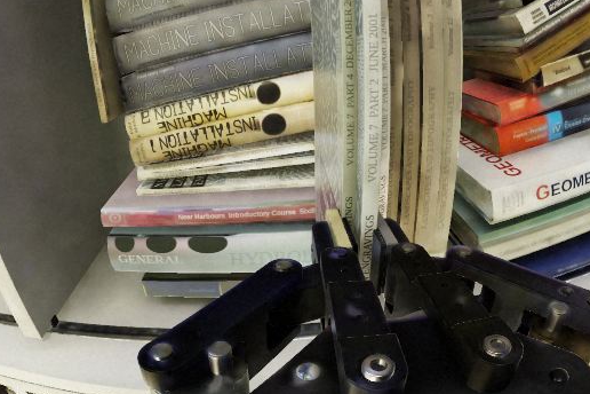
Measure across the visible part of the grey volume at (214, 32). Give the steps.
True size ~ 3.8 cm
Opposite edges: (209, 10), (218, 49)
Size in pixels = sqrt((218 - 209)**2 + (49 - 10)**2) = 40 px
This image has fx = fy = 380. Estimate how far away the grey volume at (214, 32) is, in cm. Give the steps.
Depth = focal length * true size / size in pixels = 380 * 3.8 / 40 = 36.1 cm
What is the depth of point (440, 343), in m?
0.072
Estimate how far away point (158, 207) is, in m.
0.346
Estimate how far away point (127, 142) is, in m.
0.555
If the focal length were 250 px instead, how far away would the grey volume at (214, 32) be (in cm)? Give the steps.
Depth = focal length * true size / size in pixels = 250 * 3.8 / 40 = 23.8 cm
